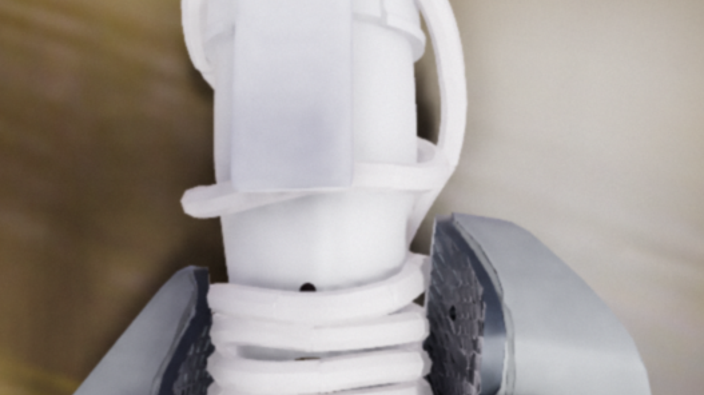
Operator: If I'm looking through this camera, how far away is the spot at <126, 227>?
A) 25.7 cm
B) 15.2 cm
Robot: B
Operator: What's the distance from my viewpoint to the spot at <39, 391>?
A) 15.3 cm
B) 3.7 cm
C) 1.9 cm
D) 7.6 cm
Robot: A
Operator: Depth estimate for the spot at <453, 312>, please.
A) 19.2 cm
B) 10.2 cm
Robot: B
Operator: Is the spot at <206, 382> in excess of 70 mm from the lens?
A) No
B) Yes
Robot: B
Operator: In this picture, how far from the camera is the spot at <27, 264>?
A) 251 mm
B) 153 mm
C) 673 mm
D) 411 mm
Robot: B
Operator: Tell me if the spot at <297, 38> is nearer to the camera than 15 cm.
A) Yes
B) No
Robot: A
